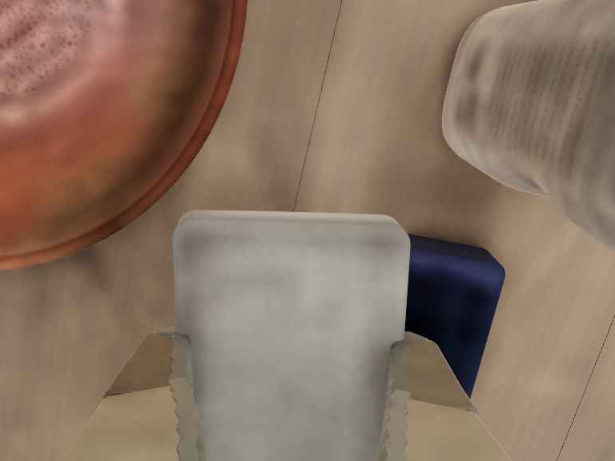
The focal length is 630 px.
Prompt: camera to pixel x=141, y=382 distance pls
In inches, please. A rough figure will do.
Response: 5 in

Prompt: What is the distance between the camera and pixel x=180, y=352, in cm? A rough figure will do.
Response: 15 cm

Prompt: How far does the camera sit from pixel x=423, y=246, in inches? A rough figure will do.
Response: 10 in

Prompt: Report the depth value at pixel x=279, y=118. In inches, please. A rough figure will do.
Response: 11 in

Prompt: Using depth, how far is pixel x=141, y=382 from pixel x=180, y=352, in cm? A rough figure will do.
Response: 2 cm

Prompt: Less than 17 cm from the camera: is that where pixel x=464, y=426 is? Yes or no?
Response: Yes

